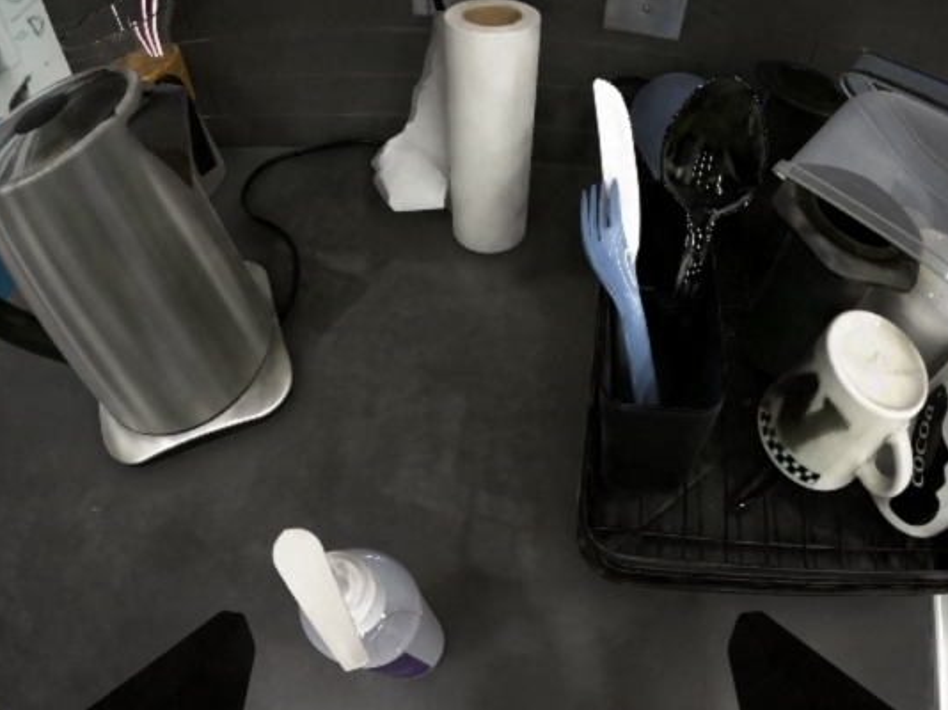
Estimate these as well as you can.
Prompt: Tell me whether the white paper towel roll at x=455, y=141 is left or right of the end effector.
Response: left

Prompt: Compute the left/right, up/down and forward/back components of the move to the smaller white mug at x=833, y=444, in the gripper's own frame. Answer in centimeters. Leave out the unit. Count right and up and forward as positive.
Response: 19.4, -6.7, 18.8

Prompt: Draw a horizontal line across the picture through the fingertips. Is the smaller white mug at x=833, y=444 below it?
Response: No

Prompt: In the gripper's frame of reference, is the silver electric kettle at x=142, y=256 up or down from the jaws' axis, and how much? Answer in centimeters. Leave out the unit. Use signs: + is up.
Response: 3.8

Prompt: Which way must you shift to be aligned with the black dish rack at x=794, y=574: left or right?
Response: right

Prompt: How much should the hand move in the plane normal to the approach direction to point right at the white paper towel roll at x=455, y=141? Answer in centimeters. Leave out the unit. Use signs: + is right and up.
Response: -2.8, 9.2

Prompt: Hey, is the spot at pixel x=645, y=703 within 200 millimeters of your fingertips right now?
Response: No

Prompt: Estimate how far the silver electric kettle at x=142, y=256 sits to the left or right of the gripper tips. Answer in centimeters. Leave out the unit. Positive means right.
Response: -18.9

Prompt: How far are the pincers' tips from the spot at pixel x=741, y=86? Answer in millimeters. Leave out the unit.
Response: 275

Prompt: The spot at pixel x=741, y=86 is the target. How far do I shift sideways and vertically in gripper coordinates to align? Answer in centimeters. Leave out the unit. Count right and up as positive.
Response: 12.5, 12.2

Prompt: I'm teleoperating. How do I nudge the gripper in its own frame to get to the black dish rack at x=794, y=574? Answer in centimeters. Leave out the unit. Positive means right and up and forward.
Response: 13.6, -9.0, 11.1

